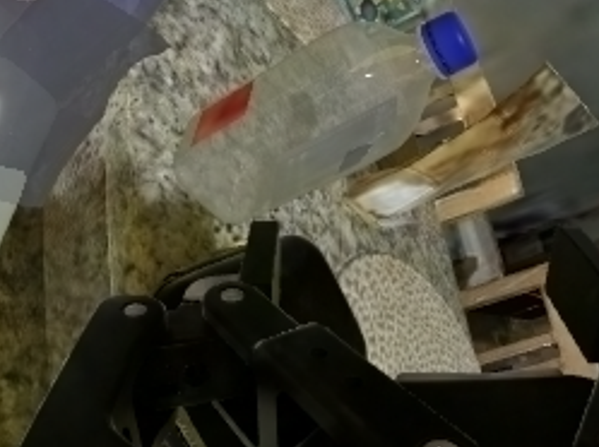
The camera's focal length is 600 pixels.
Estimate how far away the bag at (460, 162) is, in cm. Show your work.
Real span ≈ 22.0 cm
Endpoints: (376, 215), (574, 92)
Apparent span = √((574 - 376)² + (215 - 92)²) = 233 px
Depth = focal length × real span / apparent span = 600 × 22.0 / 233 = 56.7 cm
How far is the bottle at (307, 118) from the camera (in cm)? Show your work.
Real span ≈ 15.4 cm
Endpoints: (180, 182), (430, 57)
Apparent span = √((430 - 180)² + (182 - 57)²) = 280 px
Depth = focal length × real span / apparent span = 600 × 15.4 / 280 = 33.0 cm
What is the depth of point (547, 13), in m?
1.339
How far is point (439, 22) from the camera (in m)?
0.288
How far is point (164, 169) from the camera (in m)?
0.340
